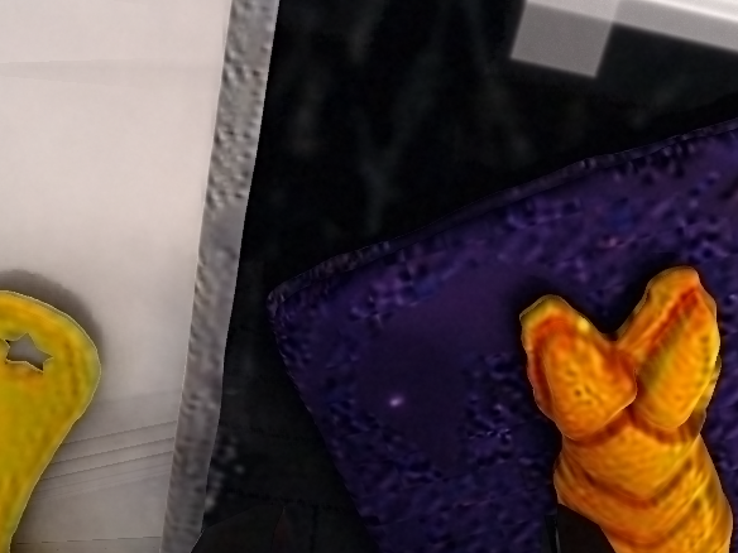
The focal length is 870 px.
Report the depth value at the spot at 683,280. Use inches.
Around 5.5 inches.
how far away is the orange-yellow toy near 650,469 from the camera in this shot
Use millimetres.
Around 146 millimetres.
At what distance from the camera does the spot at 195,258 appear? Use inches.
Around 6.5 inches.
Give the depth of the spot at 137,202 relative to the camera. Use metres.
Around 0.160 metres.
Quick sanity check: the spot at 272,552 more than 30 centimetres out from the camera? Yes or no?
No.
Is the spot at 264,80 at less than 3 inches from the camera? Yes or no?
No.
